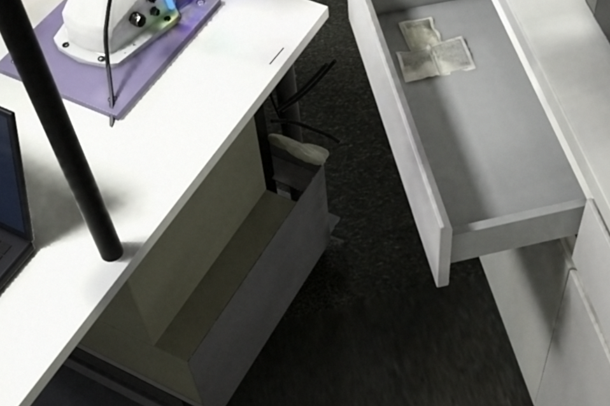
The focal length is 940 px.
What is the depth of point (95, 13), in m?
1.54
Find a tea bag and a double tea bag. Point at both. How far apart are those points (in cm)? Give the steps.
Tea bag: at (425, 33), depth ≈ 169.0 cm
Double tea bag: at (426, 67), depth ≈ 163.7 cm
Gap in the image plane ≈ 6.3 cm
Depth gap = 169.0 - 163.7 = 5.3 cm
Straight-line distance = sqrt(gap in the image plane^2 + depth gap^2) = sqrt(6.3^2 + 5.3^2) = 8.2 cm
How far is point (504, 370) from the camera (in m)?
2.04
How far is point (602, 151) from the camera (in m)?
1.28
